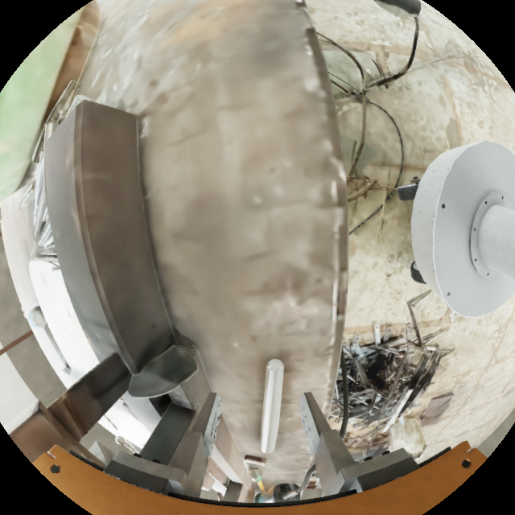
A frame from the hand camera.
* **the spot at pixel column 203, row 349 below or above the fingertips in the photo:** Above.
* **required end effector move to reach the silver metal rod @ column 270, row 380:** Right by 0.7 centimeters; up by 1.1 centimeters; forward by 1.3 centimeters.
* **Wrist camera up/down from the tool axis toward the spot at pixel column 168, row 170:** Up.
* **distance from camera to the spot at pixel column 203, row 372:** 15.0 centimeters.
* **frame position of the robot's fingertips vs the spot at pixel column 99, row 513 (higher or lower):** Higher.
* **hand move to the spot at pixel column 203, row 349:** Left by 4.3 centimeters; up by 2.0 centimeters; forward by 3.9 centimeters.
